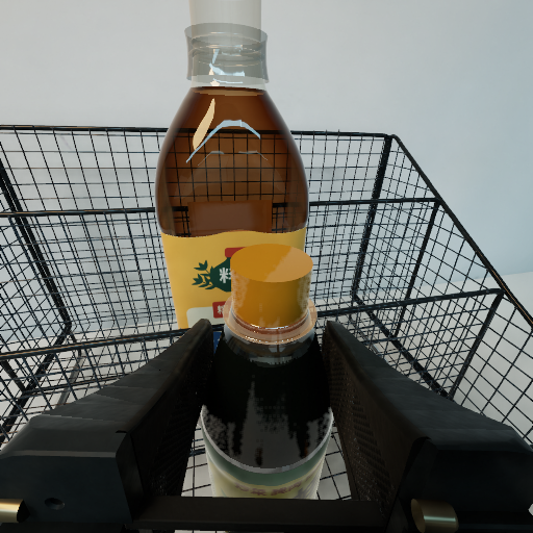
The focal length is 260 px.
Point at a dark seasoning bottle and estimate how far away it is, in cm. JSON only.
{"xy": [280, 365], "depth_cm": 8.0}
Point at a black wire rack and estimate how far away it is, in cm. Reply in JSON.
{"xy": [60, 348], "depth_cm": 12.2}
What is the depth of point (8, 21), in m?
0.204
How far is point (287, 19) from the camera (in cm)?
24.3
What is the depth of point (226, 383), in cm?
8.7
